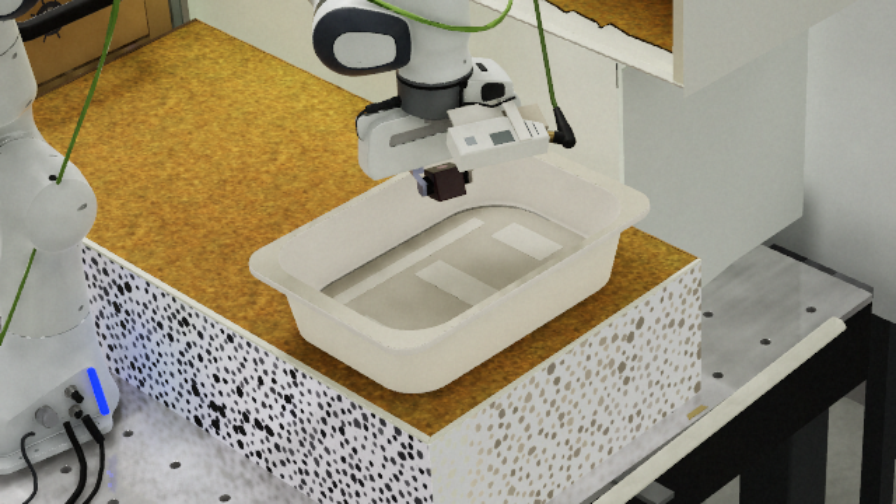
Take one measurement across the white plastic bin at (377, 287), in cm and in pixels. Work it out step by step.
True size: about 41.7 cm
Opposite edges: (307, 341), (610, 178)
Size in the image = sqrt((610 - 307)^2 + (341 - 178)^2) = 344 px
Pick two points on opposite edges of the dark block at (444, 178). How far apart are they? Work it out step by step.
True size: about 4.5 cm
Opposite edges: (441, 163), (448, 199)
Size in the image = sqrt((448 - 441)^2 + (199 - 163)^2) = 37 px
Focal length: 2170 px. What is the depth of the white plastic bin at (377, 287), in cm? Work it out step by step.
Distance from the camera = focal length * true size / size in the image = 2170 * 41.7 / 344 = 263.0 cm
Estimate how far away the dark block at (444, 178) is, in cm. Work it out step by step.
Distance from the camera = focal length * true size / size in the image = 2170 * 4.5 / 37 = 263.9 cm
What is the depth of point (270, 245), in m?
2.533
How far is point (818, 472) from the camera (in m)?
3.047
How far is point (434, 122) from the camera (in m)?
2.495
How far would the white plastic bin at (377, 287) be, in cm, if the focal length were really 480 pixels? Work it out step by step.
Distance from the camera = focal length * true size / size in the image = 480 * 41.7 / 344 = 58.2 cm
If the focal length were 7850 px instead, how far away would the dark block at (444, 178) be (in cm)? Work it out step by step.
Distance from the camera = focal length * true size / size in the image = 7850 * 4.5 / 37 = 954.7 cm
